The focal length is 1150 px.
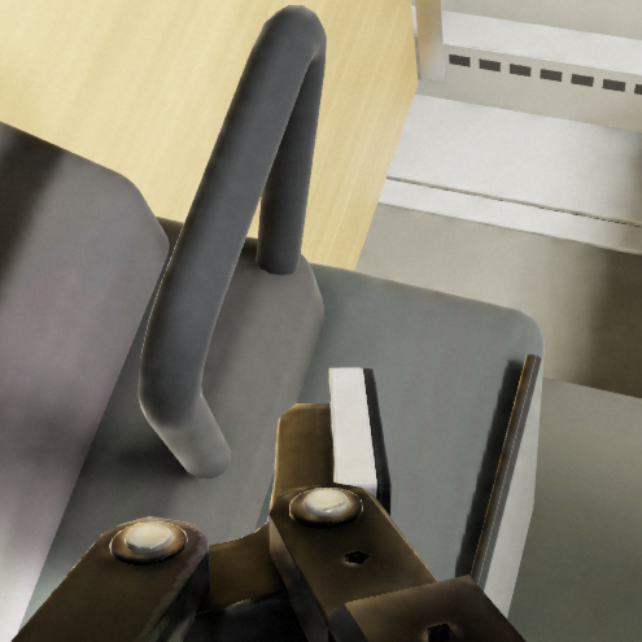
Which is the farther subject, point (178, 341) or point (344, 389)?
point (178, 341)

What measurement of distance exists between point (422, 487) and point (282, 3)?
0.341 metres

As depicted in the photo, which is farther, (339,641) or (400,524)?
(400,524)

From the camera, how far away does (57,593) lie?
108 mm

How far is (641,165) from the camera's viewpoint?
3.046ft

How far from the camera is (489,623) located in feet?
0.310

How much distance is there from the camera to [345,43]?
2.433ft

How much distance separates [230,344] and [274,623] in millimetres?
229

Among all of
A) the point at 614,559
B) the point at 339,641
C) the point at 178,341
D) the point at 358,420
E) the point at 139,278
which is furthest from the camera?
the point at 614,559

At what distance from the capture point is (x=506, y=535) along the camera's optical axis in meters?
0.400

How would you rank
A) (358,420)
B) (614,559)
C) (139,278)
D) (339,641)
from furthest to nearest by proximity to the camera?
(614,559) > (139,278) > (358,420) > (339,641)

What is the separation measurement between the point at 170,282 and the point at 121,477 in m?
0.106

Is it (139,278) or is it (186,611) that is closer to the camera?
(186,611)

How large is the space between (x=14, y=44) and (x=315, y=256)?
16.41 inches

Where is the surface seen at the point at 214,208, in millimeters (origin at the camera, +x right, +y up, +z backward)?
(-23, 24, -247)

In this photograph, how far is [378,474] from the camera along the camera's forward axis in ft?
0.433

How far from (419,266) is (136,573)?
2.676 ft

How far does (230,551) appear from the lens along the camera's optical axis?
0.123 meters

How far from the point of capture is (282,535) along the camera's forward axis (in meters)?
0.117

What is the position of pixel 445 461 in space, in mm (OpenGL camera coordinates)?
(39, -44, -360)

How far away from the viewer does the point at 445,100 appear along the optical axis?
3.232ft

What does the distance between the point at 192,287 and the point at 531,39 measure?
2.400ft

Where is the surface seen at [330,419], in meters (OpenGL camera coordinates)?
(0.001, -0.013, -0.155)
